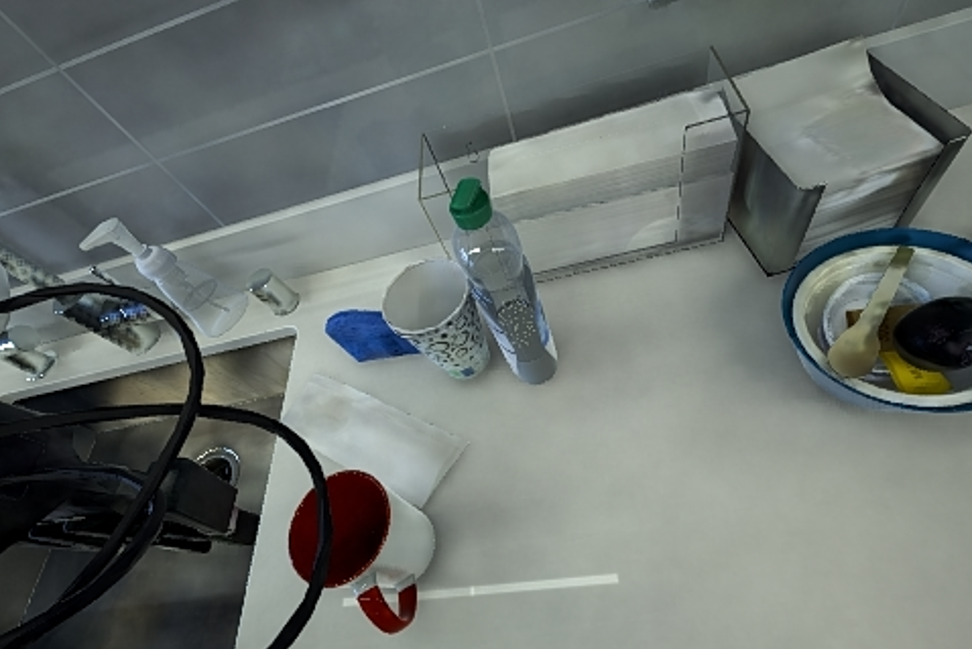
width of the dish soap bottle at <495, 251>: 5.0cm
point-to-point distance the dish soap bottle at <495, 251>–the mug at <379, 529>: 29.6cm
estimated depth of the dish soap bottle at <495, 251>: 33.3cm
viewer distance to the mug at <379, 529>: 44.8cm
